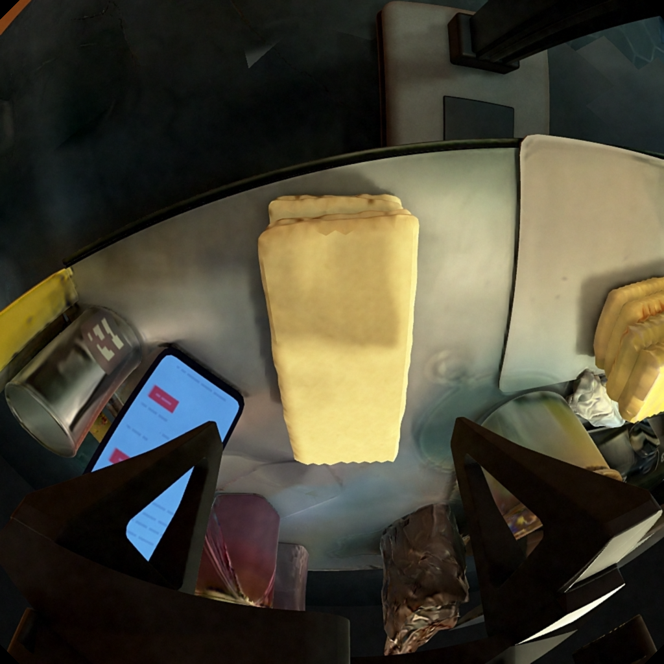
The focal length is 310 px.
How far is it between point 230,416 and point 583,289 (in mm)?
287

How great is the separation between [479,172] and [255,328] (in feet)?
0.590

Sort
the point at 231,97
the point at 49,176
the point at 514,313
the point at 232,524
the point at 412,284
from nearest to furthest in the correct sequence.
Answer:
the point at 412,284 → the point at 514,313 → the point at 232,524 → the point at 231,97 → the point at 49,176

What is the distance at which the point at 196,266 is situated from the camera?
19.5 cm

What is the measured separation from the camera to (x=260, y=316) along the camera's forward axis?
8.38 inches

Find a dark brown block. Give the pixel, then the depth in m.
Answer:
(415, 588), 0.296 m

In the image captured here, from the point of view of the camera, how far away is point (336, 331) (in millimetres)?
146

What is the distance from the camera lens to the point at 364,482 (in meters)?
0.319

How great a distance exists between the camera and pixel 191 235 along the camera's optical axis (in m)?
0.183

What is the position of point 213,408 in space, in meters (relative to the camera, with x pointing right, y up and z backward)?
(-0.091, -0.059, -0.226)

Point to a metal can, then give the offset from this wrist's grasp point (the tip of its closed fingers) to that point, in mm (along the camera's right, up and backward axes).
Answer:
(113,350), offset (-170, 24, -91)

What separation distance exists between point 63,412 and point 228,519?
244 millimetres

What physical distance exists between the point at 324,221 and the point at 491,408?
8.90 inches

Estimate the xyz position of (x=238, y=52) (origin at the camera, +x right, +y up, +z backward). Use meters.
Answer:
(-0.290, 0.867, -0.669)

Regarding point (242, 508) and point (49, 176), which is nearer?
point (242, 508)

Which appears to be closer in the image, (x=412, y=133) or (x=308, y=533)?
(x=308, y=533)

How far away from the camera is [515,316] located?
19.7 centimetres

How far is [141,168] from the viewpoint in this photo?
864 millimetres

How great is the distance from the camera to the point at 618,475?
0.480 ft
